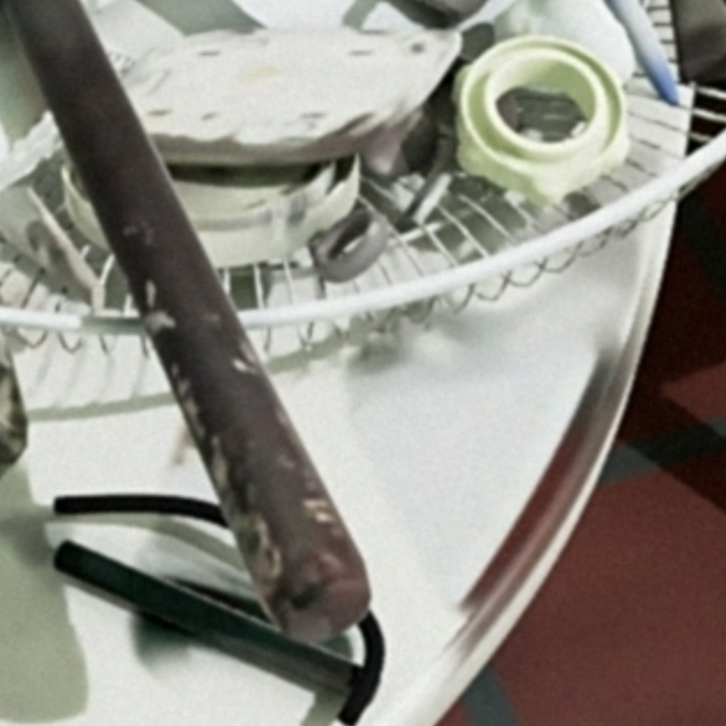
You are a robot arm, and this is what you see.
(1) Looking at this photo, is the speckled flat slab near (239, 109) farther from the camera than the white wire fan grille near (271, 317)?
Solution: Yes.
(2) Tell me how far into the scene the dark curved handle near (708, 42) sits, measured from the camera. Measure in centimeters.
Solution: 53.9 centimetres or so.
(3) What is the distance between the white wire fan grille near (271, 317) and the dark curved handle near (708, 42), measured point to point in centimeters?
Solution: ~18.3 centimetres
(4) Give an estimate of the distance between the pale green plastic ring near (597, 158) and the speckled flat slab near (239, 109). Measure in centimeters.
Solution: Approximately 10.9 centimetres.
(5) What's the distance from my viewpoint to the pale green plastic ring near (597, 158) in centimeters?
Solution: Close to 51.1 centimetres.
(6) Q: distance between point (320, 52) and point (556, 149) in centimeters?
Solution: 9.1 centimetres
